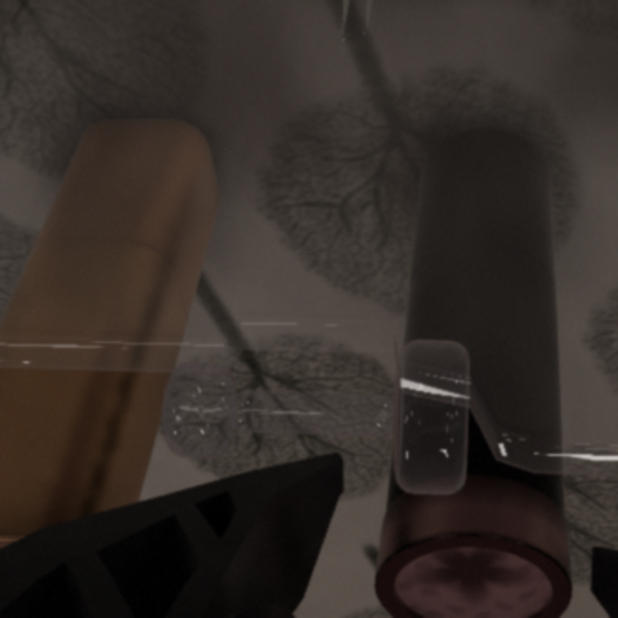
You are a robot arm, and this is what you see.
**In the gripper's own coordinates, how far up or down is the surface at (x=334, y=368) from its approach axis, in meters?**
down: 0.012 m

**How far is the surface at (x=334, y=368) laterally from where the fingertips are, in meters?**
left: 0.028 m

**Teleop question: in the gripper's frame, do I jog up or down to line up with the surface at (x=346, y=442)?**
down

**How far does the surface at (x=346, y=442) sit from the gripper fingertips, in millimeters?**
99 mm

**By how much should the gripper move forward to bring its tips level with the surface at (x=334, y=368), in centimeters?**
8.0 cm

